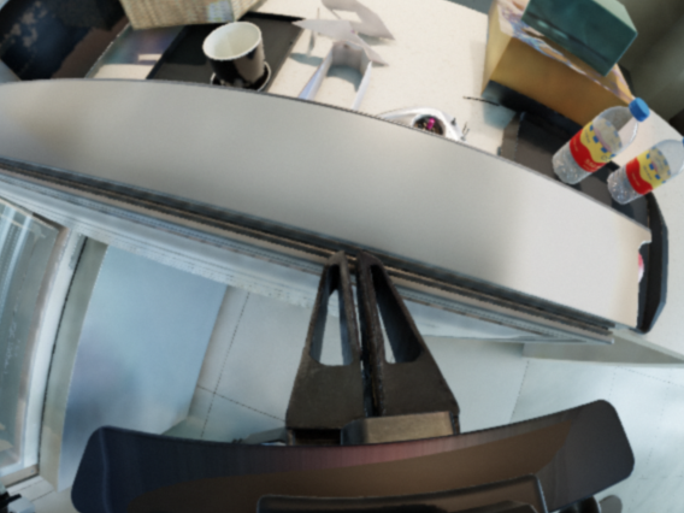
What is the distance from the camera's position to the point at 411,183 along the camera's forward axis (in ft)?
0.418

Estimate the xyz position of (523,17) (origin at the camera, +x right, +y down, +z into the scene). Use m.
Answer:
(0.304, -0.398, 0.405)

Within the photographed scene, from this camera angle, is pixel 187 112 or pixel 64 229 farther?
pixel 64 229

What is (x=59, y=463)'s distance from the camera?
0.391 metres

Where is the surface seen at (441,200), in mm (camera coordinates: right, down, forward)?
(39, -22, 127)

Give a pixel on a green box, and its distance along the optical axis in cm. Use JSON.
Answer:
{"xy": [591, 42], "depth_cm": 36.3}

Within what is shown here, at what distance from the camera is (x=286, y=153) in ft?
0.419

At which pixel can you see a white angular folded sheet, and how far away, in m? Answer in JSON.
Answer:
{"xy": [346, 29], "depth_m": 0.463}

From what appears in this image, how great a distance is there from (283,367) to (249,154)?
118.8 centimetres

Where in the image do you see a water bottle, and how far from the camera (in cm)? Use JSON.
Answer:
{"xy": [593, 148], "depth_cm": 38.4}

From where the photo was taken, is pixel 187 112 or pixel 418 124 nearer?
pixel 187 112

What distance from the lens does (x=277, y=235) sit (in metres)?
0.128

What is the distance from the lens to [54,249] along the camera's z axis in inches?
17.11

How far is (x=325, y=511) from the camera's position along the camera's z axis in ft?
0.107

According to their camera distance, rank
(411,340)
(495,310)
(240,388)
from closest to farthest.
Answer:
(411,340) < (495,310) < (240,388)

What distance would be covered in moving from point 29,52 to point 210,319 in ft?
3.315

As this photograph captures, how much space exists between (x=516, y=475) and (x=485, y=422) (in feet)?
4.685

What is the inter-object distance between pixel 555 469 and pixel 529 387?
1.504 meters

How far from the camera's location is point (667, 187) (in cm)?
51.5

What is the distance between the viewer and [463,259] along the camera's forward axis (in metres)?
0.122
